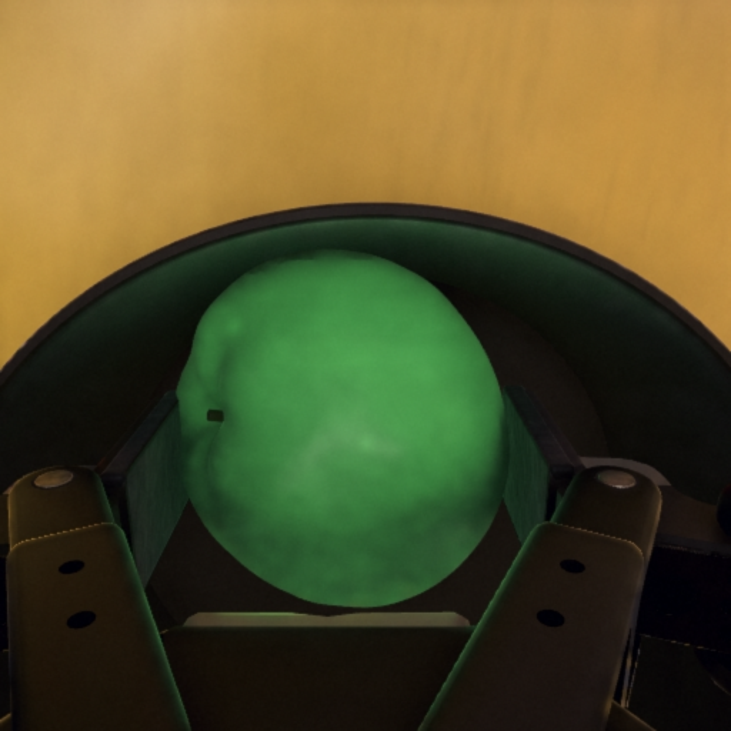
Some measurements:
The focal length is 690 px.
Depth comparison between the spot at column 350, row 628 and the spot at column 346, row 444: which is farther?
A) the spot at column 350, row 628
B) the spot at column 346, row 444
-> B) the spot at column 346, row 444
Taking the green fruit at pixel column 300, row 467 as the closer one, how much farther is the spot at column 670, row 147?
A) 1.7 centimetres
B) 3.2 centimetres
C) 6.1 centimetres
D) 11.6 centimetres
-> C) 6.1 centimetres
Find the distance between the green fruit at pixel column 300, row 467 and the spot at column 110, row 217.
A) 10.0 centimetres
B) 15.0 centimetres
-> A) 10.0 centimetres
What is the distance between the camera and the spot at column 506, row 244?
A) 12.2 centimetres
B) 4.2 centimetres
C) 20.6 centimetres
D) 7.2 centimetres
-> A) 12.2 centimetres
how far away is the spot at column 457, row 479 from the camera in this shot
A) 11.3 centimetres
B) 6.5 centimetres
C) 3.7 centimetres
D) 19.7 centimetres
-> A) 11.3 centimetres
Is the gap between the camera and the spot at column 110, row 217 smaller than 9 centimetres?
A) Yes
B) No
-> B) No
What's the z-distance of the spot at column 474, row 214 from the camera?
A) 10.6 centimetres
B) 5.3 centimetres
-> A) 10.6 centimetres
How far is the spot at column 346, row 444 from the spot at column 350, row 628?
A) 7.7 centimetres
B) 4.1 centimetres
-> B) 4.1 centimetres
